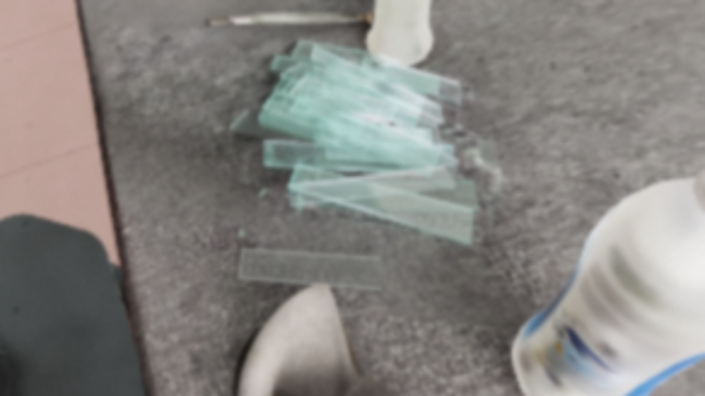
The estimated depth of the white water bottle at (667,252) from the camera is 22.7 cm.
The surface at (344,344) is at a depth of 36.8 cm.
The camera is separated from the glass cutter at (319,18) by 55.6 cm.
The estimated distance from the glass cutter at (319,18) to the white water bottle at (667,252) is 41.3 cm.
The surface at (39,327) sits 71.7 cm from the camera.
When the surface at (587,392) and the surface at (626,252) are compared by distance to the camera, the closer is the surface at (626,252).
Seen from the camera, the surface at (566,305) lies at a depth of 29.4 cm.
